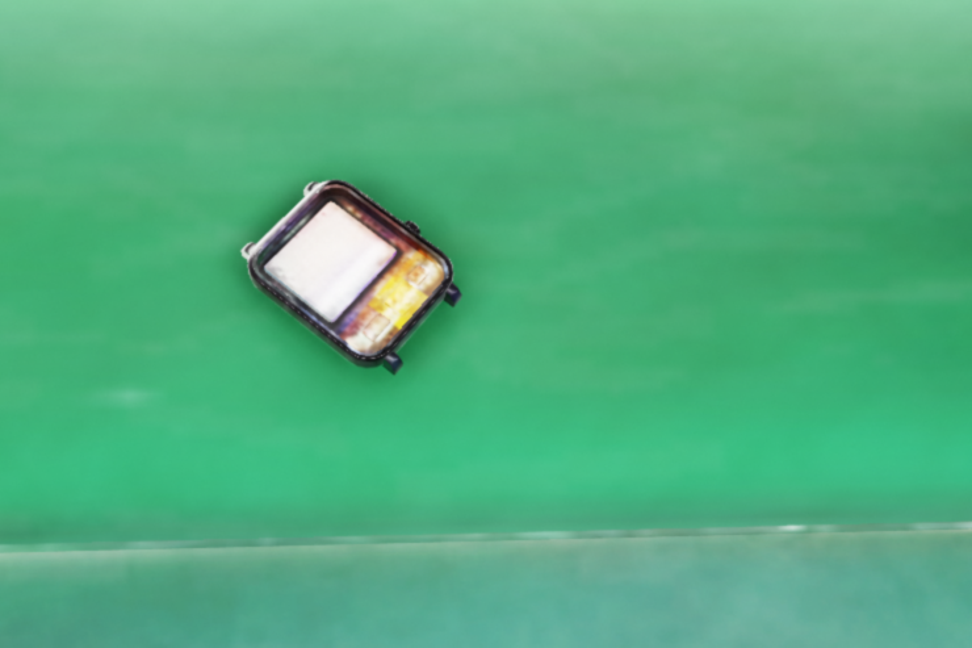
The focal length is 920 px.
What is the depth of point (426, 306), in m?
0.232
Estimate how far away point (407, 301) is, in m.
0.236
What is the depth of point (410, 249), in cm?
24.4
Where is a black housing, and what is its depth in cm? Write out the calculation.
Location: (340, 288)
Edge pixels: (285, 215), (420, 324)
Size in pixels = √((420 − 285)² + (324 − 215)²) = 174 px
Physical size ≈ 4.6 cm
Distance from the camera = focal length × physical size ÷ size in pixels = 920 × 4.6 ÷ 174 = 24.3 cm
